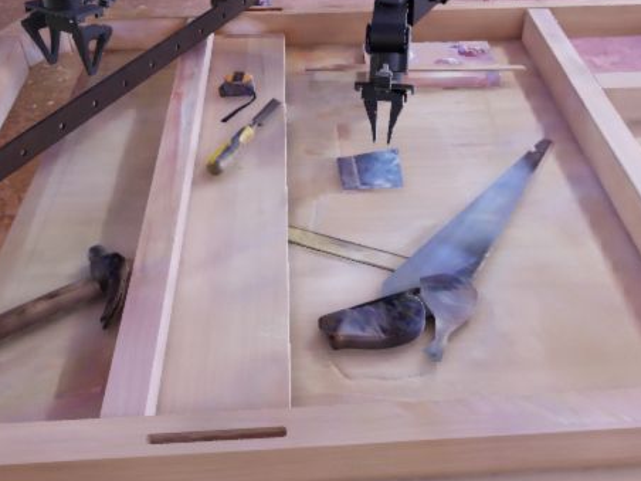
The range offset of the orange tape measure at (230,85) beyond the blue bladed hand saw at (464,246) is 272 millimetres.
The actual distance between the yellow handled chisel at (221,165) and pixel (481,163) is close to 451 millimetres.
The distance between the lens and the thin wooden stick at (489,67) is 1434 millimetres.
